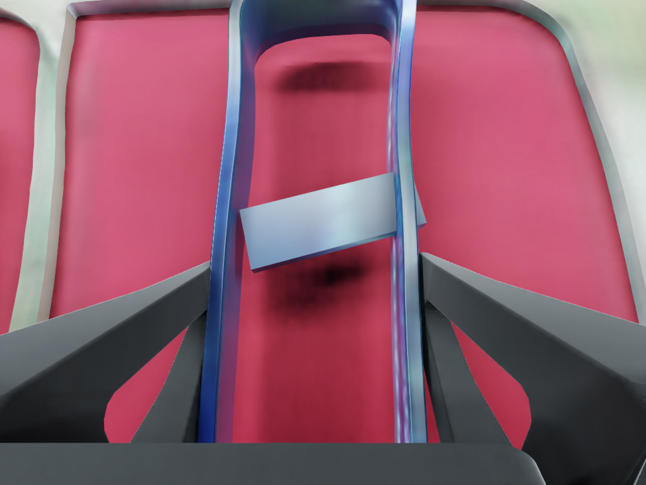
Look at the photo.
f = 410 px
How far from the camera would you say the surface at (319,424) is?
0.130 m

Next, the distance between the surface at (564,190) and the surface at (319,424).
0.120 m

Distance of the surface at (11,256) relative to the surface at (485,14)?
0.205 m

